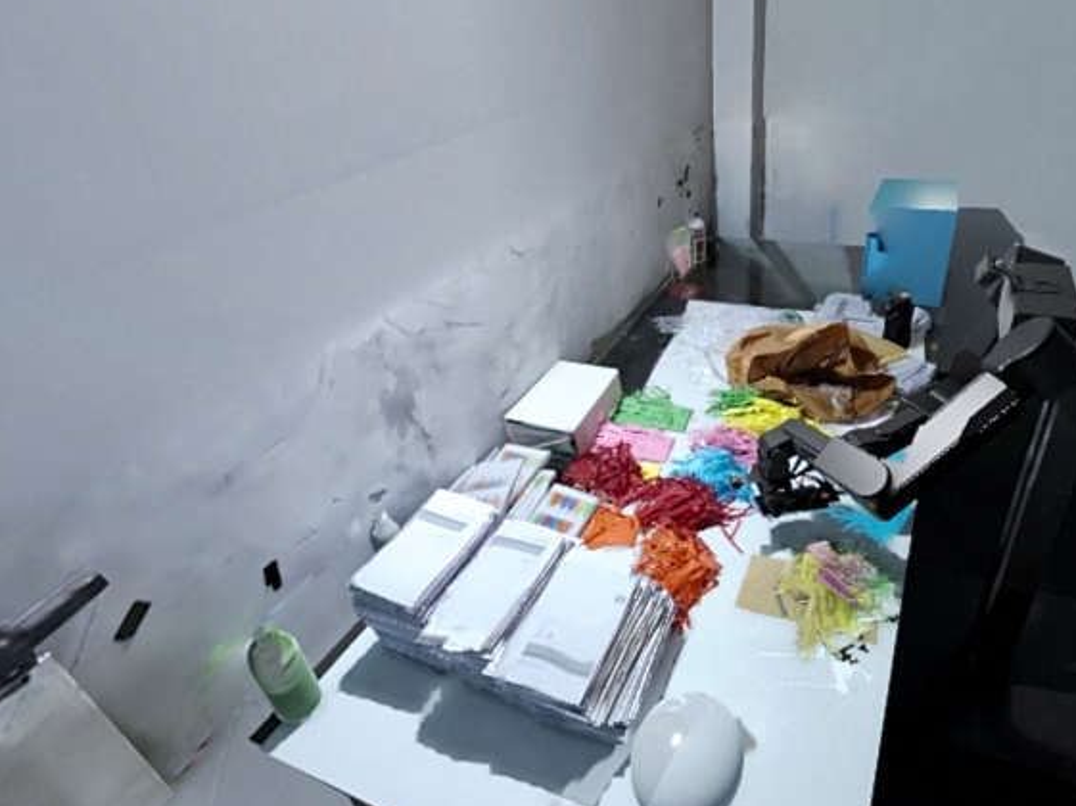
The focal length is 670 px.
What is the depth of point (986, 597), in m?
1.806
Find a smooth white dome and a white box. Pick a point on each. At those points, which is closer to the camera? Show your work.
Smooth white dome: pixel (701, 785), depth ≈ 109.5 cm
White box: pixel (557, 413), depth ≈ 198.8 cm
Compare the depths: 109.5 < 198.8
Answer: smooth white dome
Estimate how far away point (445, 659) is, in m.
1.400
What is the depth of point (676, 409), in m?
2.159
